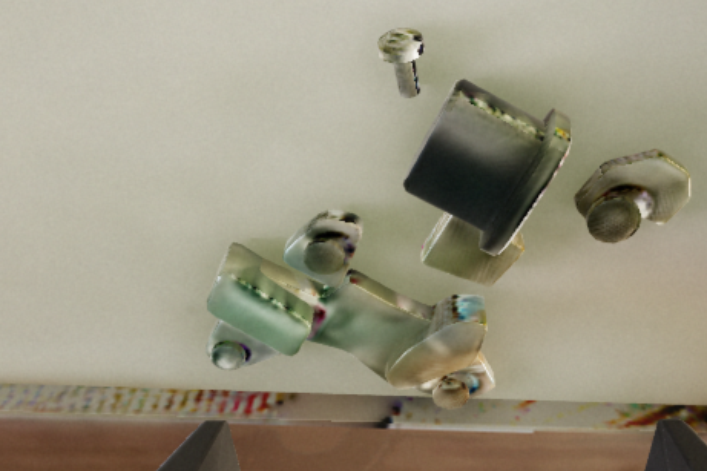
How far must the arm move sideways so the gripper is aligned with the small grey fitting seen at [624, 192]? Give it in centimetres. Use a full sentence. Measured sideways from the fingers, the position of the small grey fitting seen at [624, 192] is 3 centimetres to the right.
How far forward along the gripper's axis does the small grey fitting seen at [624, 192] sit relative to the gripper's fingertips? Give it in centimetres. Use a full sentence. The forward distance from the fingertips along the gripper's axis to the small grey fitting seen at [624, 192] is 3 centimetres.
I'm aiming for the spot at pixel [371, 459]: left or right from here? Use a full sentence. With respect to the fingers, the spot at pixel [371, 459] is located on the left.
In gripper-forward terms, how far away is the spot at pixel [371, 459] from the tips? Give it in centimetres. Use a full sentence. Projected onto the approach axis, the distance from the fingertips to the spot at pixel [371, 459] comes to 2 centimetres.
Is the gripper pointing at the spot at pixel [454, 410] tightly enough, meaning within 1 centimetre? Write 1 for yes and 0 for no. 0
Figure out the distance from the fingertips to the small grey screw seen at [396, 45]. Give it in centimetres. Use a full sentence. The gap from the gripper tips to the small grey screw seen at [396, 45] is around 5 centimetres.
